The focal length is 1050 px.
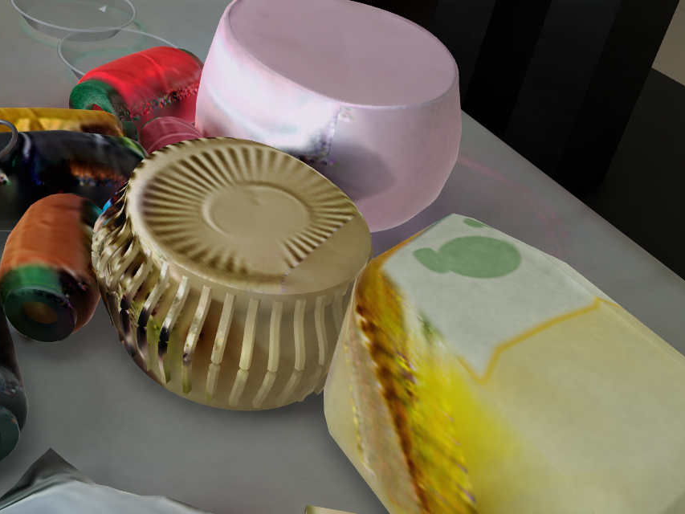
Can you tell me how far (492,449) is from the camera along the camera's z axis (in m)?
0.222

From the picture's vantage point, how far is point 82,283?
0.929 feet

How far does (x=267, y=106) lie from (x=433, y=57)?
72mm

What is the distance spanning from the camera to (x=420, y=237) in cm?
27.1

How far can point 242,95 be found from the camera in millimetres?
345

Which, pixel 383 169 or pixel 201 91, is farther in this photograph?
pixel 201 91

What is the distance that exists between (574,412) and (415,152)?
14.7cm

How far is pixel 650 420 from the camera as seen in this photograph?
225mm

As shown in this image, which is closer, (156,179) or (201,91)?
(156,179)

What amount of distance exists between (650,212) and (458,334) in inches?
23.62

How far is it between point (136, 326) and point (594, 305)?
119 millimetres

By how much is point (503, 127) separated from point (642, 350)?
631 millimetres

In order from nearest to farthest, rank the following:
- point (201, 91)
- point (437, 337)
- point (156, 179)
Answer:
1. point (437, 337)
2. point (156, 179)
3. point (201, 91)

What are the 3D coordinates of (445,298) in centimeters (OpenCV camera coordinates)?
(2.4, 1.0, 24.5)

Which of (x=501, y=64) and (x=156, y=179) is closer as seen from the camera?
(x=156, y=179)

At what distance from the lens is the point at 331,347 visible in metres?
0.281

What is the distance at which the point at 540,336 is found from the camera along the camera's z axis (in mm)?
241

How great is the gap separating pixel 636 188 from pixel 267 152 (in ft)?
1.884

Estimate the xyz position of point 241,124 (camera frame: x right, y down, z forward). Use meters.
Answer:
(-0.033, -0.044, 0.347)

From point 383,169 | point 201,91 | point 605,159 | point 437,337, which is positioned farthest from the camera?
point 605,159

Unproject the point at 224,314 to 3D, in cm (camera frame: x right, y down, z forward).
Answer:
(-3.0, 1.4, 26.5)

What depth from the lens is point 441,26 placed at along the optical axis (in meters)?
0.794

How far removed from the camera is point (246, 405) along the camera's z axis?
0.937 ft
